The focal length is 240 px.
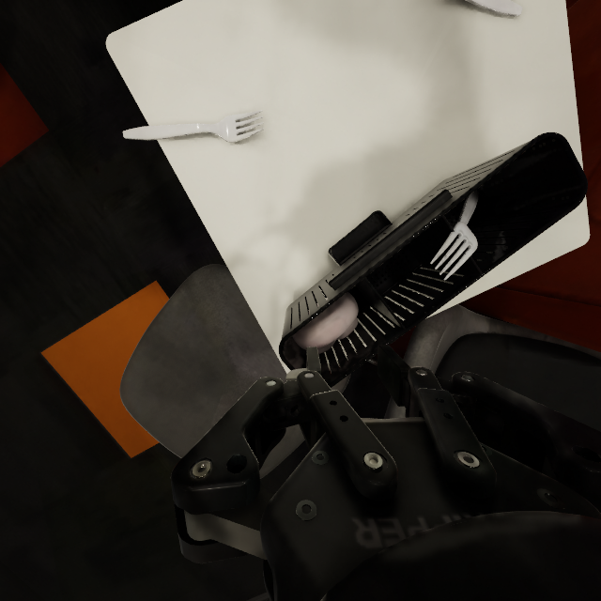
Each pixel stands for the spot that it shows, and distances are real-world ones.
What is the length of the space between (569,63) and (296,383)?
0.432 meters

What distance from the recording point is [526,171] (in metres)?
0.206

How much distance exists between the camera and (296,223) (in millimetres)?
289

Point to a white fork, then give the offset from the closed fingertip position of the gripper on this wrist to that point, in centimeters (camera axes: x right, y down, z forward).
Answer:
(226, 130), offset (-11.2, -22.5, 9.9)

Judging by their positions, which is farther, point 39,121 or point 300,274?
point 39,121

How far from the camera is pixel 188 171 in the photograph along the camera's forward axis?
0.277 m

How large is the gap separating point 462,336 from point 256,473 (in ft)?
2.086

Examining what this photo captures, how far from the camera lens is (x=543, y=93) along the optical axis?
26.4 centimetres

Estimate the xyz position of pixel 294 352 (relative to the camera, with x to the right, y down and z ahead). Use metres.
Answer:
(-0.006, 0.050, 0.235)

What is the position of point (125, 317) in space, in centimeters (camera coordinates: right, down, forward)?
(-71.9, 7.1, 100.1)

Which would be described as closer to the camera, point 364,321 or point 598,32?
point 364,321

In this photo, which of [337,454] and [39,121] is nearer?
[337,454]

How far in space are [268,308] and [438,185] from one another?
0.243 meters

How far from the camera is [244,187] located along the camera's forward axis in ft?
0.921

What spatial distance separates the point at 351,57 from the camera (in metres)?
0.256

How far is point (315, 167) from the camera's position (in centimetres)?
27.7

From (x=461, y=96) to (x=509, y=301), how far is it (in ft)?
1.688

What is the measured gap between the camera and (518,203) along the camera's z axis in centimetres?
22.8
